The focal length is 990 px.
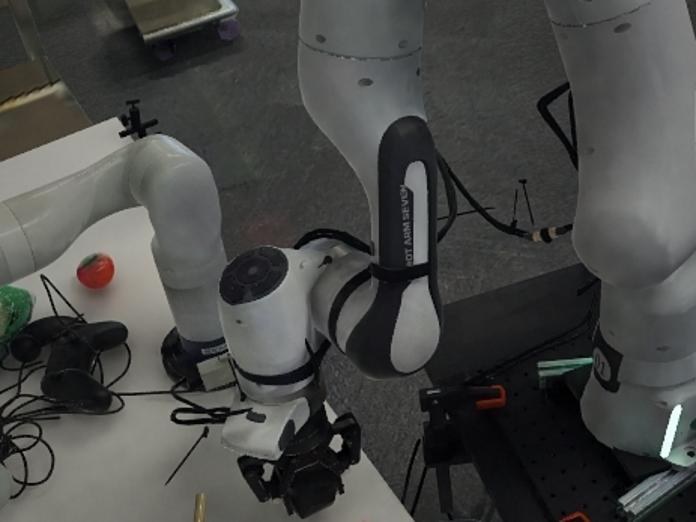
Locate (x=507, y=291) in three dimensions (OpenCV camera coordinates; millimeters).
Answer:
(224, 42, 1409)

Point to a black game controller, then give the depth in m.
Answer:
(62, 358), 1.389 m

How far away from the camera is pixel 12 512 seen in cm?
124.9

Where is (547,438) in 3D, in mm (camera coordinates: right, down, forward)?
(238, 212, 1193)

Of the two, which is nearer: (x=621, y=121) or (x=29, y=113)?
(x=621, y=121)

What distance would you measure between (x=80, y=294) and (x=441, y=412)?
0.642m

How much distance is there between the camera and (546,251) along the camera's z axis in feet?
8.545

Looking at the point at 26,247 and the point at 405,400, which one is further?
the point at 405,400

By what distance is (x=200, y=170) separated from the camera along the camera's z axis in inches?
46.87

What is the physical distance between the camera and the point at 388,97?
853mm

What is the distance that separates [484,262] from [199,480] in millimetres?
1488

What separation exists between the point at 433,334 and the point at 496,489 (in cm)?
31.5

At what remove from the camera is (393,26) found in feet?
2.720

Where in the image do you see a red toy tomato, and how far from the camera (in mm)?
[102,273], 1537 mm

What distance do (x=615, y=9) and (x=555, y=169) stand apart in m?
2.089

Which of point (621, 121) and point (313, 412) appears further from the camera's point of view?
point (313, 412)

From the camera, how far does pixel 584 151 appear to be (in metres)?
0.905

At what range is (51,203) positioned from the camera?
113.1 cm

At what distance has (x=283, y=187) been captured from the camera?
117.69 inches
